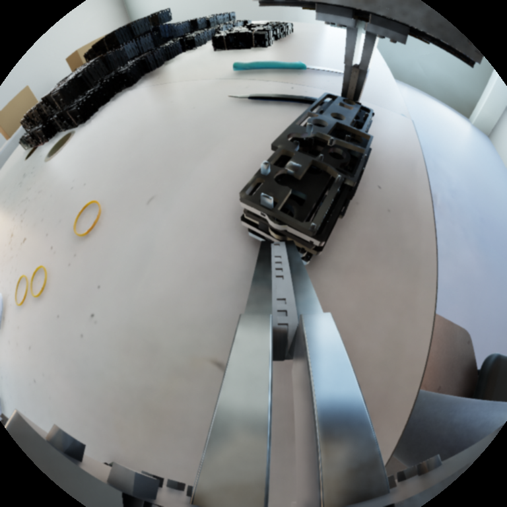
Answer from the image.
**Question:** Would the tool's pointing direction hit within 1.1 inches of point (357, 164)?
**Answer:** no

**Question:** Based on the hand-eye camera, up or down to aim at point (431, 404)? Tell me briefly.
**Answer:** Down, as the camera sees it.

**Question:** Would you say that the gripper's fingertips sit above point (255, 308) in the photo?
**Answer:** Yes.

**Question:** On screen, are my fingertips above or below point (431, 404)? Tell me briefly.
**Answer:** In the image, the fingertips are above point (431, 404).

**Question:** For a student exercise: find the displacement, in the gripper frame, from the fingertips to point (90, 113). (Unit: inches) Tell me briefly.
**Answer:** Roughly 11.4 inches left, 6.0 inches up and 7.8 inches forward.

